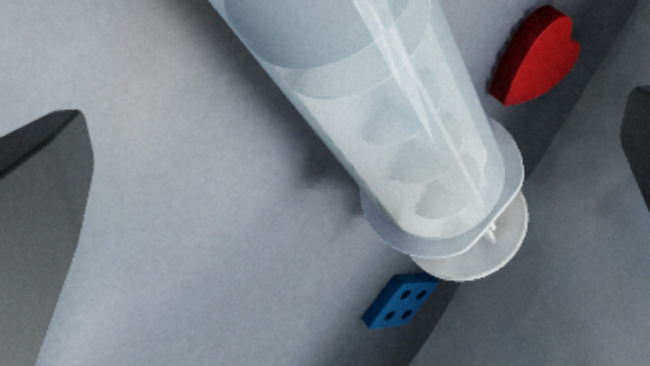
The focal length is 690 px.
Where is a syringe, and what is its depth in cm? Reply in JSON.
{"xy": [462, 203], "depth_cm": 31.0}
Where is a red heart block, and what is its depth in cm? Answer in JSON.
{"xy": [539, 44], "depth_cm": 37.9}
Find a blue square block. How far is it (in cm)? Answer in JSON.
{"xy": [402, 291], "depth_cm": 48.1}
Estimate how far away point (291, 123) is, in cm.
32.5
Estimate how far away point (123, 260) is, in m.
0.317
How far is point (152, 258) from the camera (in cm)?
32.8
